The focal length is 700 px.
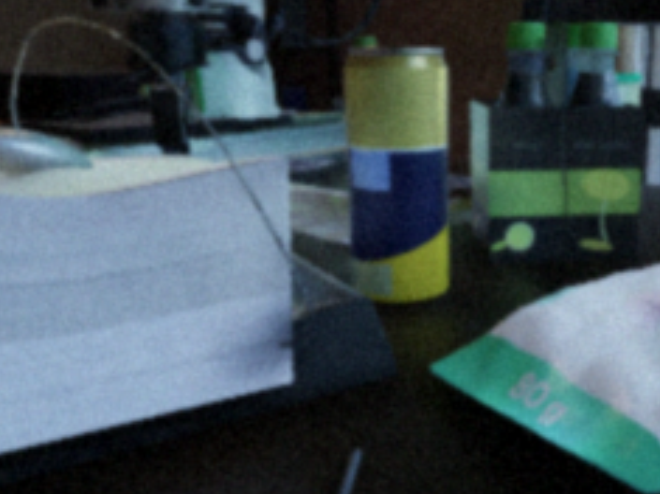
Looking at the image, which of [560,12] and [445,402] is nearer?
[445,402]

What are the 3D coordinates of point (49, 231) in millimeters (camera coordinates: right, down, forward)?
(-91, -6, 271)

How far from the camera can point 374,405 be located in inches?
11.63

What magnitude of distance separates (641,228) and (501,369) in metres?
0.337

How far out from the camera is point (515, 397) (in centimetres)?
25.6

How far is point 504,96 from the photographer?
46.1cm

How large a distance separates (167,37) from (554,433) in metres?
0.650

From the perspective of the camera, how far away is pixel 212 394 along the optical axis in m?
0.273

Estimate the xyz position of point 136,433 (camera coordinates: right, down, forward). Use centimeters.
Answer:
(-6.4, 6.6, 28.0)

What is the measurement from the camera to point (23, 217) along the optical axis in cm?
27.0

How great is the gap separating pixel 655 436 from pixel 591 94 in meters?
0.306

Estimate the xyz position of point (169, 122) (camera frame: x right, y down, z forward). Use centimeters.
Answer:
(-14.9, -12.8, 76.0)

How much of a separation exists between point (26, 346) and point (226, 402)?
0.071 meters

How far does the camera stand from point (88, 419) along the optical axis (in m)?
0.259

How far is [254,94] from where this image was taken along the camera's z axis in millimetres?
1181

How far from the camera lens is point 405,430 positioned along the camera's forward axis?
10.75 inches

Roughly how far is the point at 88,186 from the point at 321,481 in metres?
0.155

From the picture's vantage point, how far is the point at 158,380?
0.881ft

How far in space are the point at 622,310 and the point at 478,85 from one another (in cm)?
234.4
